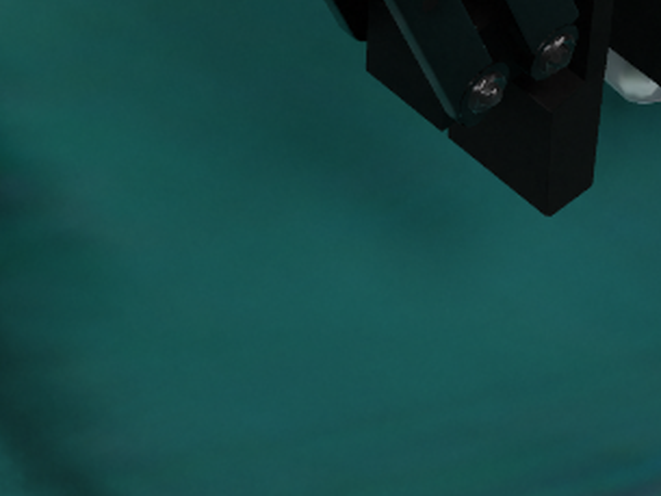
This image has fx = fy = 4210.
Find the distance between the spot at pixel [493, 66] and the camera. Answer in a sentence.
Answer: From the viewpoint of this photo, the spot at pixel [493, 66] is 0.413 metres away.
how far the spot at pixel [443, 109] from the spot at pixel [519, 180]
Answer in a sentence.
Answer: A string stretched from the spot at pixel [443, 109] to the spot at pixel [519, 180] would measure 0.027 metres.
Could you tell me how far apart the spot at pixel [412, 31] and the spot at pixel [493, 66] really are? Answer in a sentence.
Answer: Going straight from the spot at pixel [412, 31] to the spot at pixel [493, 66] covers 0.018 metres.
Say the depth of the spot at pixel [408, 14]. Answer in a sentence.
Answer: The distance from the camera to the spot at pixel [408, 14] is 0.394 metres.
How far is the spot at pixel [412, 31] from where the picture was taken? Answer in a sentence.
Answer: The depth of the spot at pixel [412, 31] is 0.397 metres.
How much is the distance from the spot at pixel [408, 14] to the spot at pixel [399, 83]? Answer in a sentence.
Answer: The spot at pixel [408, 14] and the spot at pixel [399, 83] sit about 0.029 metres from each other.
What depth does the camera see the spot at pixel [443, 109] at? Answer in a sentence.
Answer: The distance between the lens and the spot at pixel [443, 109] is 0.419 metres.
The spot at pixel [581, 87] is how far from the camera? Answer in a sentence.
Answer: The distance from the camera to the spot at pixel [581, 87] comes out to 0.431 metres.
